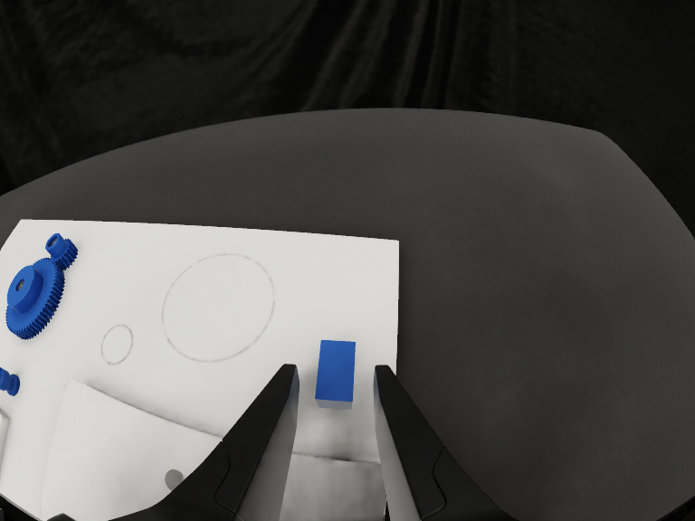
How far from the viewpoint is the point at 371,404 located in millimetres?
112

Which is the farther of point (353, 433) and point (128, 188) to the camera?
point (128, 188)

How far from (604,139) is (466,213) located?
1.091ft

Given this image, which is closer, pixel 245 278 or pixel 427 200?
pixel 245 278

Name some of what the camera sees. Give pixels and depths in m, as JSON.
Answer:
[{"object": "large blue toothed wheel", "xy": [45, 283], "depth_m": 0.130}, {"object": "small blue gear", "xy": [61, 246], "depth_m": 0.143}]

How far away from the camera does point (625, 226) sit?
0.621 feet

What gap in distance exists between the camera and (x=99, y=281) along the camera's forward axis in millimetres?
145

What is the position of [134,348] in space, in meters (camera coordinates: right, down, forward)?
(-0.107, 0.044, 0.122)

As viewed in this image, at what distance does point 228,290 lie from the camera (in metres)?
0.14

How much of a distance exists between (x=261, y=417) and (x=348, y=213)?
0.467ft

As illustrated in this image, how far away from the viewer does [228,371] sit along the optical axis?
0.12 meters

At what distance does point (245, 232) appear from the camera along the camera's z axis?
0.551ft

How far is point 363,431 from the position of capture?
0.10 meters

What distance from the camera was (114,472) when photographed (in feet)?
0.24

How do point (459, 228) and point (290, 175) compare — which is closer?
point (459, 228)

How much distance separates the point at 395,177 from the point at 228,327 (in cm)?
15.1

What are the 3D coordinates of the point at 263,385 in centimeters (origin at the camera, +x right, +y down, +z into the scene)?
(-3.5, 5.2, 11.6)

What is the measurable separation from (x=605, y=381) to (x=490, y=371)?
78 mm
